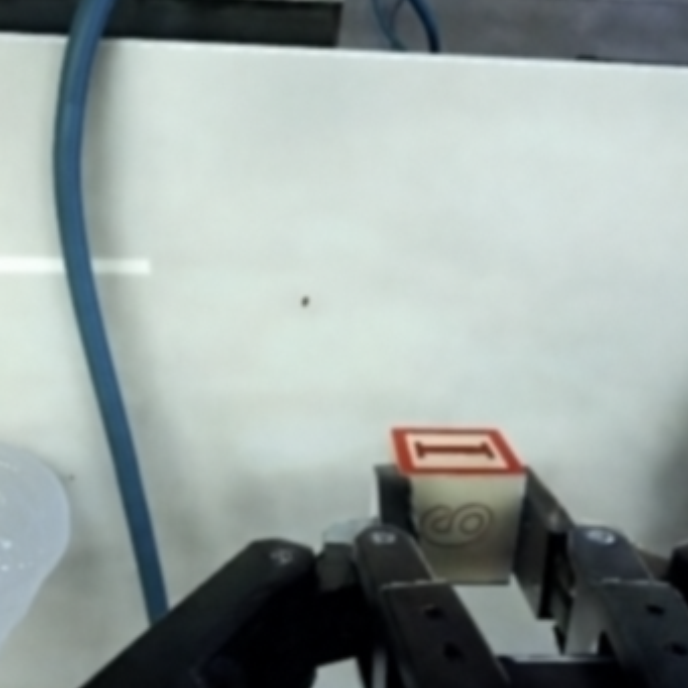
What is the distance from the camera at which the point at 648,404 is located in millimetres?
260

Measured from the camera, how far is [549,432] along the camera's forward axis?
0.262 meters

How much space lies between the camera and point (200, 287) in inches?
9.62

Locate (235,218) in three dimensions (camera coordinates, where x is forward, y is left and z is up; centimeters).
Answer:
(23.9, 3.8, 4.2)

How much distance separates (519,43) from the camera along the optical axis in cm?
104.6

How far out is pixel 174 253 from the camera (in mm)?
241

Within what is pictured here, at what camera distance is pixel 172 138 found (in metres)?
0.233

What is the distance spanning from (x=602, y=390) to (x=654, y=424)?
0.029 meters

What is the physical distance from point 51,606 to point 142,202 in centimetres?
17.5

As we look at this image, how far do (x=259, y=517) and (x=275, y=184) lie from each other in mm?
132

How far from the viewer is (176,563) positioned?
0.270m

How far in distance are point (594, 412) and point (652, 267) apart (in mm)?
61

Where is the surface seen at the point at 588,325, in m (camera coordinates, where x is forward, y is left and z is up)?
(0.252, -0.097, 0.005)

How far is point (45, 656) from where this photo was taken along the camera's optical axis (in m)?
0.279

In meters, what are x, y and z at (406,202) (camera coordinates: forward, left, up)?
(0.240, -0.023, 0.048)

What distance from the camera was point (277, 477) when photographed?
26.3 cm
